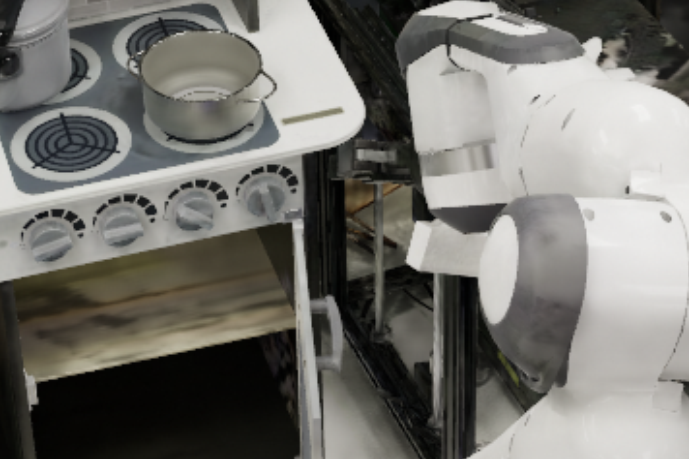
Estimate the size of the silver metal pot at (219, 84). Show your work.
Physical span ≈ 12.5 cm
Edges: (145, 111), (259, 54)
Span in the image = √((259 − 145)² + (111 − 54)²) = 127 px
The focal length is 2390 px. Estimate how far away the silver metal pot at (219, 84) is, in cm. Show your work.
Distance from the camera = focal length × physical span ÷ span in the image = 2390 × 12.5 ÷ 127 = 235.2 cm
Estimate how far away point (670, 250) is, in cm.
144.8
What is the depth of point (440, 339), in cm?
255.4
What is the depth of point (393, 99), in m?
2.421
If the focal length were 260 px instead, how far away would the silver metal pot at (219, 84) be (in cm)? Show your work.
Distance from the camera = focal length × physical span ÷ span in the image = 260 × 12.5 ÷ 127 = 25.6 cm
